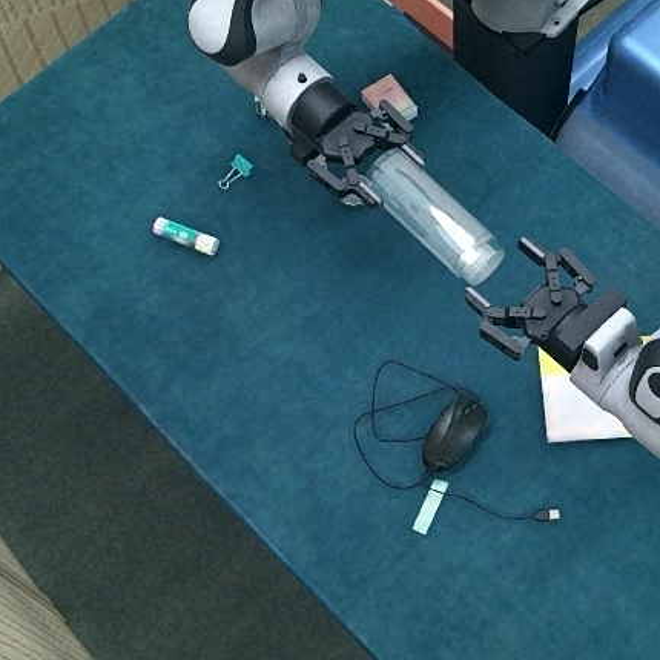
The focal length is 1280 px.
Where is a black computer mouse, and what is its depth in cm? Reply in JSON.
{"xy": [452, 422], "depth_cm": 166.9}
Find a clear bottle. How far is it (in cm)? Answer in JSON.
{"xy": [481, 250], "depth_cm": 152.9}
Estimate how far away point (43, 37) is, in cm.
238.8
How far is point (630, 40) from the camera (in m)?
1.91
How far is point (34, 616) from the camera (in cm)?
202.2
